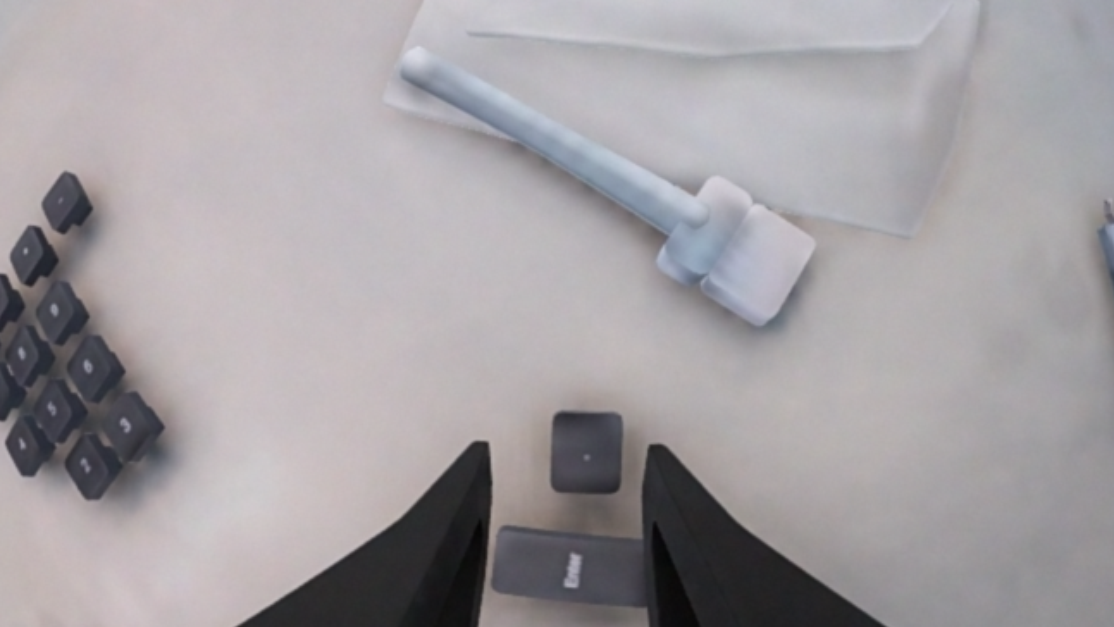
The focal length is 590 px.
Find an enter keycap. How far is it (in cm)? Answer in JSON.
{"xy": [531, 552], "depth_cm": 12.1}
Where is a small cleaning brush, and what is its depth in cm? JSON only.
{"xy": [727, 248], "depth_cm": 13.7}
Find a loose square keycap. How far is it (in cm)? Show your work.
Location: (589, 434)
Endpoints: (584, 494), (587, 411)
Span in the image = sqrt((587 - 584)**2 + (494 - 411)**2) = 83 px
Physical span ~ 1.9 cm
Distance = focal length * physical span / span in the image = 590 * 1.9 / 83 = 13.5 cm
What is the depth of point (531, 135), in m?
0.145
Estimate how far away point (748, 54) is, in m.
0.144
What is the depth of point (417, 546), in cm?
6.6
